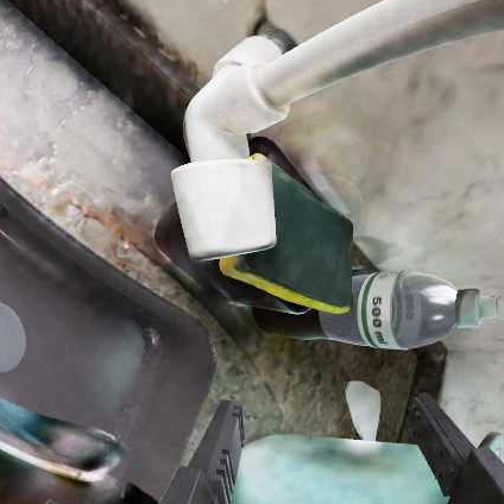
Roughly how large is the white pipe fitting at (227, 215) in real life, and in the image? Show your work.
Actual size ≈ 3.8 cm
Edge pixels: (219, 159), (233, 255)
Apparent size = √((233 - 219)² + (255 - 159)²) = 97 px
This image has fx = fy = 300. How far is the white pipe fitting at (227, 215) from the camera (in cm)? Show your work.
Distance from the camera = focal length × actual size / apparent size = 300 × 3.8 / 97 = 11.8 cm
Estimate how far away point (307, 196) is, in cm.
21.4
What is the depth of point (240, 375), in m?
0.304
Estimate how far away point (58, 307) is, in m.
0.273
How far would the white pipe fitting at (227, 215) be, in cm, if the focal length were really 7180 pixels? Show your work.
Distance from the camera = focal length × actual size / apparent size = 7180 × 3.8 / 97 = 281.3 cm
